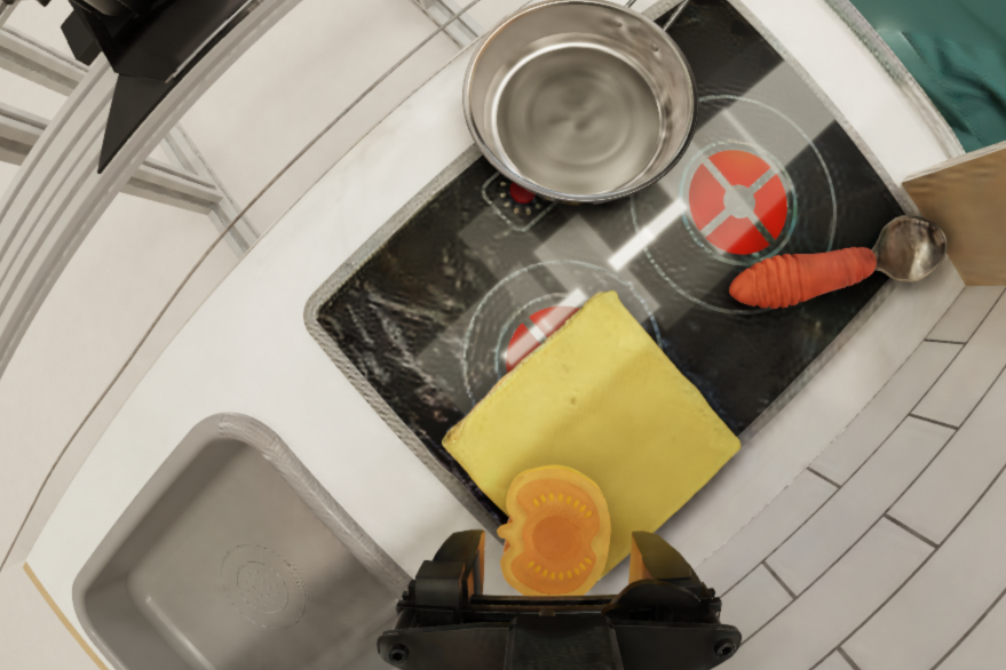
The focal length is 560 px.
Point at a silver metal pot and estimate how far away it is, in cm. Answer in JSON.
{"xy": [529, 109], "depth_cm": 24.2}
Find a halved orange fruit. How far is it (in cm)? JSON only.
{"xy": [562, 516], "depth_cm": 21.4}
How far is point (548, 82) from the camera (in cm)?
24.2
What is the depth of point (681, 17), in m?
0.24
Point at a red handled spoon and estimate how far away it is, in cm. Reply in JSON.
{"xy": [809, 276], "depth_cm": 23.4}
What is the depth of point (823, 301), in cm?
25.0
